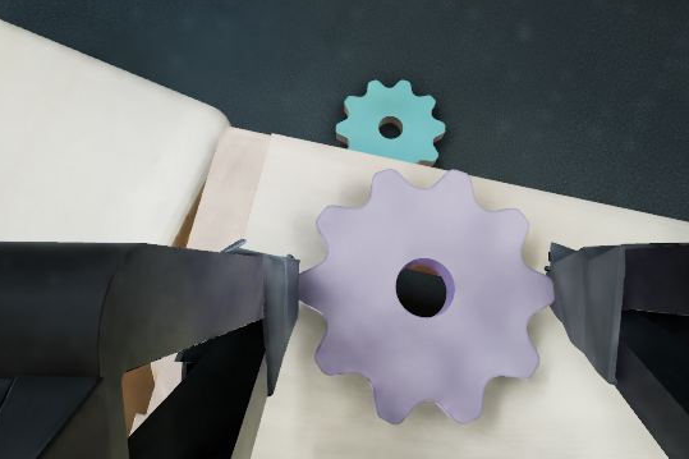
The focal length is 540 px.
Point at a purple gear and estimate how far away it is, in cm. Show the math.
Location: (367, 246)
Endpoints: (299, 297), (554, 297)
Apparent size = 554 − 299 = 255 px
Physical size ≈ 5.2 cm
Depth = focal length × physical size ÷ apparent size = 540 × 5.2 ÷ 255 = 11.0 cm
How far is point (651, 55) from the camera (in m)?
0.282
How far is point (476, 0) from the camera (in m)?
0.290
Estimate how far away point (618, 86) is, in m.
0.278
